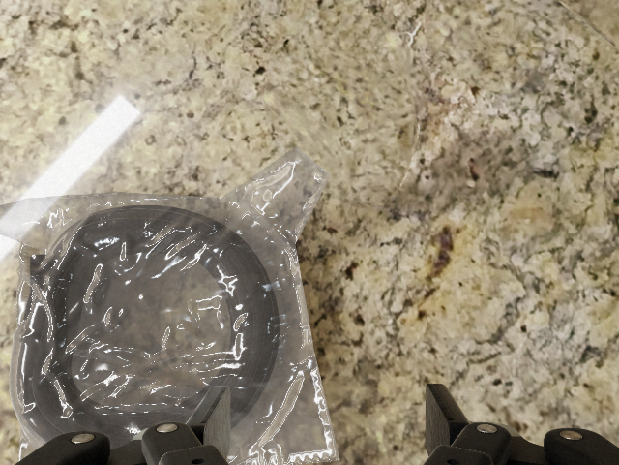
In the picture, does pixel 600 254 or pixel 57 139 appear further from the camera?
pixel 57 139

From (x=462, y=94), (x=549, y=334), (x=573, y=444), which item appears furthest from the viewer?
(x=462, y=94)

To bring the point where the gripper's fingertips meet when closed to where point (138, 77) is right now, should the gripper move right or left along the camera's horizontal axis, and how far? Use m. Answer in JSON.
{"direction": "left", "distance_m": 0.111}

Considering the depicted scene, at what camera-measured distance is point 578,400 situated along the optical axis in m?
0.31

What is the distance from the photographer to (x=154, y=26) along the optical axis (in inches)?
13.78

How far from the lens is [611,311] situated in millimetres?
315

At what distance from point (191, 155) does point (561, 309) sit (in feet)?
0.77

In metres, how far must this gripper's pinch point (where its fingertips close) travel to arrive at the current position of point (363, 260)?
0.15

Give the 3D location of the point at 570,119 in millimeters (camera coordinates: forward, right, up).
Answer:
(332, 158, 68)

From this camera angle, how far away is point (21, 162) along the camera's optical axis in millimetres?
341

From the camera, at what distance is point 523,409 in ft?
1.02

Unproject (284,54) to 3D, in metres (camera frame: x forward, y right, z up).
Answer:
(0.344, -0.015, 0.109)

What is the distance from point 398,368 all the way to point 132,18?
0.27m

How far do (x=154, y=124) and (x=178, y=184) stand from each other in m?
0.04

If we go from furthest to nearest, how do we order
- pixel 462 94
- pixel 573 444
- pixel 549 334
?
pixel 462 94
pixel 549 334
pixel 573 444

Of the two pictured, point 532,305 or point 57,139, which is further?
point 57,139

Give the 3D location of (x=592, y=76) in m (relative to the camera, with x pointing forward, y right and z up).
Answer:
(0.335, 0.173, 0.096)

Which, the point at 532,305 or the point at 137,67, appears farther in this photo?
the point at 137,67

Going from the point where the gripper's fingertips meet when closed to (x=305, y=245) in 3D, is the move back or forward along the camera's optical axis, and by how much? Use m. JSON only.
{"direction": "forward", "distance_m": 0.140}

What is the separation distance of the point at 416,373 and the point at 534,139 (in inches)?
6.15

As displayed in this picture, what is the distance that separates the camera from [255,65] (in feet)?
1.13

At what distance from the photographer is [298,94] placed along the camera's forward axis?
13.40 inches

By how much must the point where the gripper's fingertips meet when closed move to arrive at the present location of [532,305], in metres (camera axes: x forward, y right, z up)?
(0.130, 0.123, 0.017)

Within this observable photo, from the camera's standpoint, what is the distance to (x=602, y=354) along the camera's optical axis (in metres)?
0.31

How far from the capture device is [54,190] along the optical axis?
0.34 meters

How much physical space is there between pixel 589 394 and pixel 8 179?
36.1 cm

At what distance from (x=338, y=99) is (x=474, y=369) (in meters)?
0.18
